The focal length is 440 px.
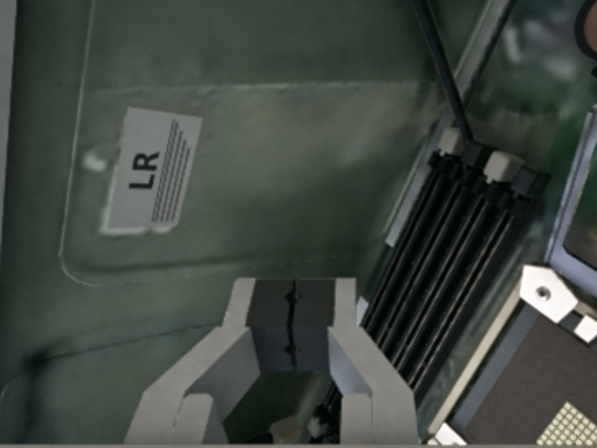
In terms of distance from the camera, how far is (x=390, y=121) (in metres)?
0.148

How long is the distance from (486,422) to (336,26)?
0.140 meters

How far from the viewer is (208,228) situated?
0.130 m

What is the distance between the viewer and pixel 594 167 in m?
0.126

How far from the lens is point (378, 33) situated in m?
0.126

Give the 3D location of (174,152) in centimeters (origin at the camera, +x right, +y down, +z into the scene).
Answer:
(-2.9, -1.7, 11.2)

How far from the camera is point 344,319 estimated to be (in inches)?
3.97

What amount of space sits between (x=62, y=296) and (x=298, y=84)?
0.080 meters

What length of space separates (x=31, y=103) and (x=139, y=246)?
4.2cm

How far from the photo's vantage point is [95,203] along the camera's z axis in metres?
0.108

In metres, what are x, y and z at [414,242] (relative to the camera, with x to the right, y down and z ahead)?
(0.047, 0.007, 0.170)

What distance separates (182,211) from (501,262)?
10.6cm

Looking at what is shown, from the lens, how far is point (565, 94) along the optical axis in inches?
5.19

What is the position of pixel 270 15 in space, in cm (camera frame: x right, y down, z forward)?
(-0.6, -4.9, 10.6)

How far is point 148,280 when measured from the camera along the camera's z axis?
0.129 meters

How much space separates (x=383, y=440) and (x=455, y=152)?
108mm

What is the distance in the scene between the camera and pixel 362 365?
9.0 centimetres
